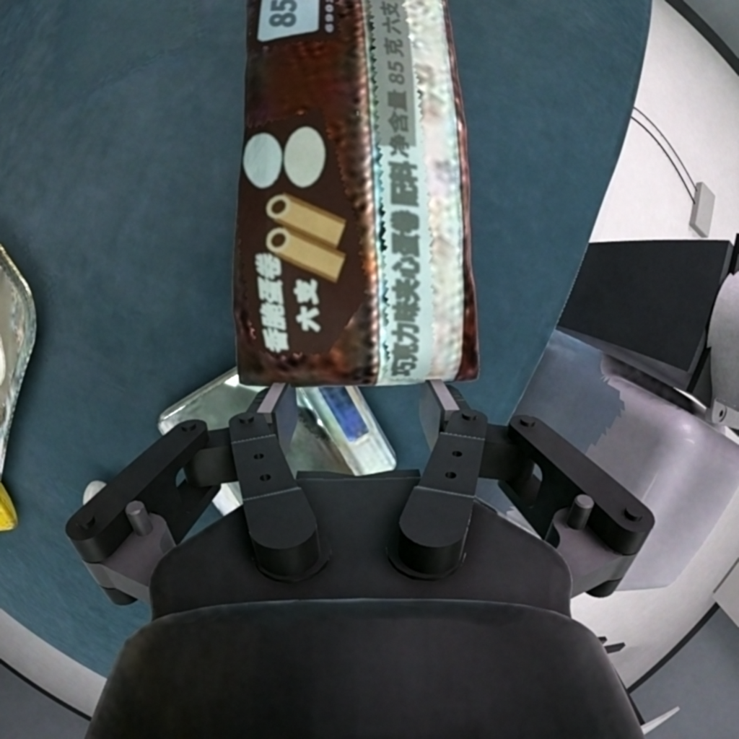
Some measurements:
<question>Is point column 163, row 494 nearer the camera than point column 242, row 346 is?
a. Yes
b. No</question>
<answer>a</answer>
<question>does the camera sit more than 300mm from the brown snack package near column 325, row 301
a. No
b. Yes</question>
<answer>a</answer>
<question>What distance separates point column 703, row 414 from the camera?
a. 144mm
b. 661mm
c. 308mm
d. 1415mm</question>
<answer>c</answer>
